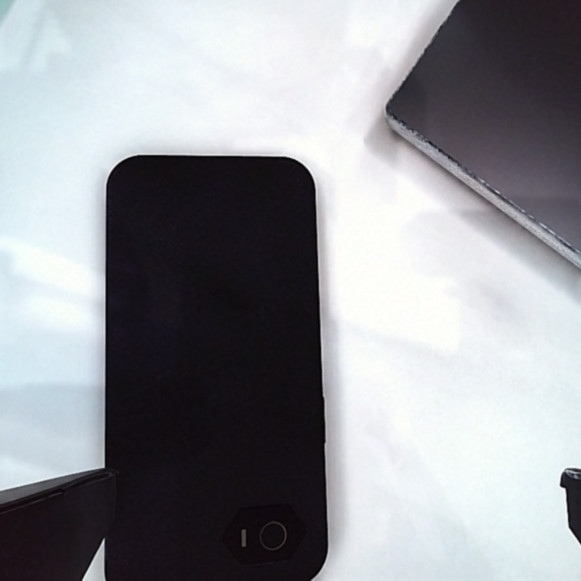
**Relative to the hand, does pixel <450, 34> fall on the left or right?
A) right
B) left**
A) right

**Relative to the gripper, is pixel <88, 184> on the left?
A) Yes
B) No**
A) Yes

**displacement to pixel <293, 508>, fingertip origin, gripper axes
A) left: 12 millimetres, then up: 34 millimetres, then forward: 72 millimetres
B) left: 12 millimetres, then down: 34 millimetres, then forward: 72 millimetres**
B) left: 12 millimetres, then down: 34 millimetres, then forward: 72 millimetres

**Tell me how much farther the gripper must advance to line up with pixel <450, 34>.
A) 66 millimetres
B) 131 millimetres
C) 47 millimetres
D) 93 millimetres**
A) 66 millimetres

